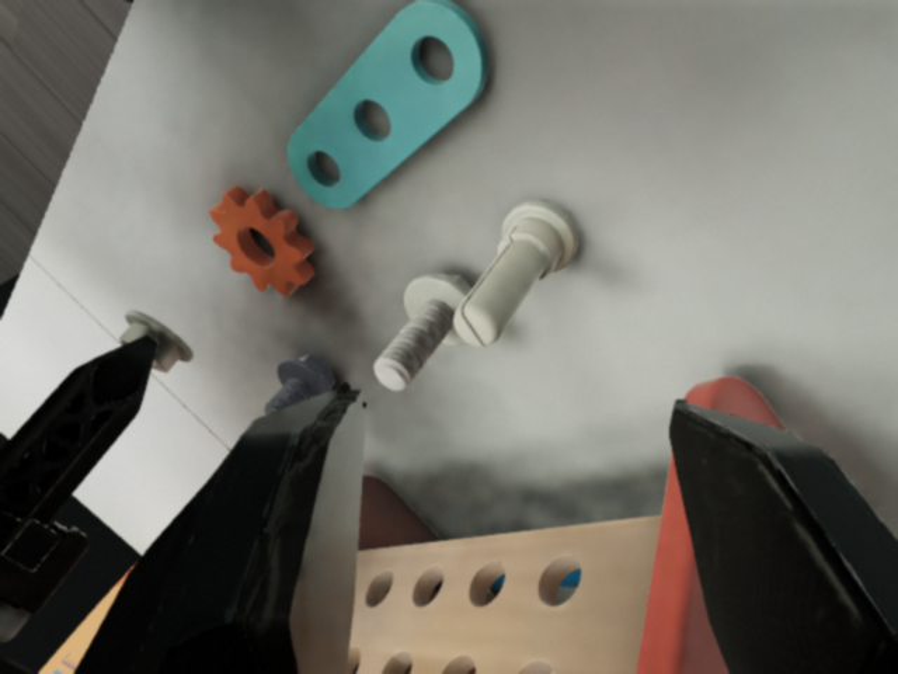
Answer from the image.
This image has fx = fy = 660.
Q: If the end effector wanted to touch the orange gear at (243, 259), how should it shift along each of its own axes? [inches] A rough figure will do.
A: Left: 4 inches, then down: 2 inches, then forward: 8 inches
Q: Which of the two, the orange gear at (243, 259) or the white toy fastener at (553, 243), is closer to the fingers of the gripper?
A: The white toy fastener
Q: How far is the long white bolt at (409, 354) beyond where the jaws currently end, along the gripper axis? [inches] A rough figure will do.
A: 5 inches
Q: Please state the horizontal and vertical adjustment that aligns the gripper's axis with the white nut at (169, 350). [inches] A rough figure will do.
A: Left: 5 inches, then down: 3 inches
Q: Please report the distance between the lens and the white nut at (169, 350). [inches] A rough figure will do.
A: 11 inches
